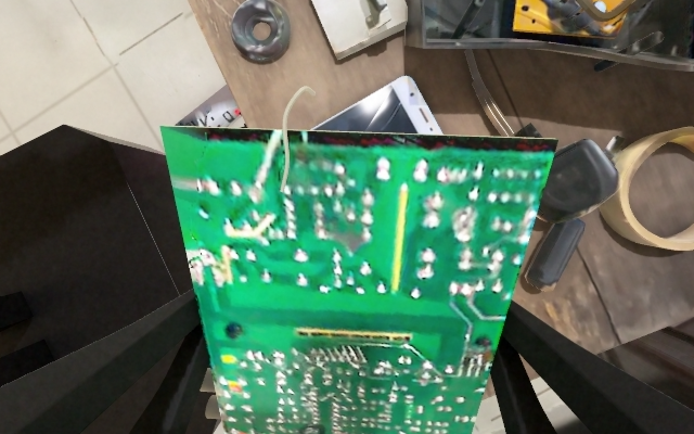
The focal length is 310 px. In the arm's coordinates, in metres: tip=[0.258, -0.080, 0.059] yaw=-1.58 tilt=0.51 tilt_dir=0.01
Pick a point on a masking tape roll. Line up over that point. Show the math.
Masking tape roll: at (622, 221)
Going straight down, the gripper lands at: (356, 244)
Offset right in the image ~ 0.193 m
Offset up in the image ~ 0.025 m
Image right, in the arm's axes = (cos(yaw), sin(yaw)) = (cos(-1.58), sin(-1.58)) = (-0.009, -1.000)
Image up, in the arm's axes = (-sin(yaw), cos(yaw)) = (1.000, -0.009)
Move = offset right * image right + offset up * image up = 0.193 * (-0.009, -1.000) + 0.025 * (1.000, -0.009) = (0.023, -0.193) m
New position = tip + move = (0.258, -0.080) + (0.023, -0.193) = (0.281, -0.273) m
Length of the move = sqrt(0.023**2 + (-0.193)**2) = 0.194 m
Lined up before the move (within 0.02 m)? 0.194 >= 0.02, so no
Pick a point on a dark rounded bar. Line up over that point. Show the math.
Dark rounded bar: at (544, 272)
Going straight down, the gripper lands at: (356, 244)
Offset right in the image ~ 0.137 m
Offset up in the image ~ -0.013 m
Image right, in the arm's axes = (cos(yaw), sin(yaw)) = (cos(-1.58), sin(-1.58)) = (-0.009, -1.000)
Image up, in the arm's axes = (-sin(yaw), cos(yaw)) = (1.000, -0.009)
Move = offset right * image right + offset up * image up = 0.137 * (-0.009, -1.000) + (-0.013) * (1.000, -0.009) = (-0.014, -0.137) m
New position = tip + move = (0.258, -0.080) + (-0.014, -0.137) = (0.244, -0.217) m
Length of the move = sqrt((-0.014)**2 + (-0.137)**2) = 0.138 m
Lined up before the move (within 0.02 m)? 0.138 >= 0.02, so no
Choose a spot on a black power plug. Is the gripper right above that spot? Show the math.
Black power plug: at (579, 176)
Going straight down, the gripper lands at: (356, 244)
Offset right in the image ~ 0.155 m
Offset up in the image ~ 0.056 m
Image right, in the arm's axes = (cos(yaw), sin(yaw)) = (cos(-1.58), sin(-1.58)) = (-0.009, -1.000)
Image up, in the arm's axes = (-sin(yaw), cos(yaw)) = (1.000, -0.009)
Move = offset right * image right + offset up * image up = 0.155 * (-0.009, -1.000) + 0.056 * (1.000, -0.009) = (0.055, -0.156) m
New position = tip + move = (0.258, -0.080) + (0.055, -0.156) = (0.313, -0.236) m
Length of the move = sqrt(0.055**2 + (-0.156)**2) = 0.165 m
Lined up (within 0.02 m)? 0.165 >= 0.02, so no
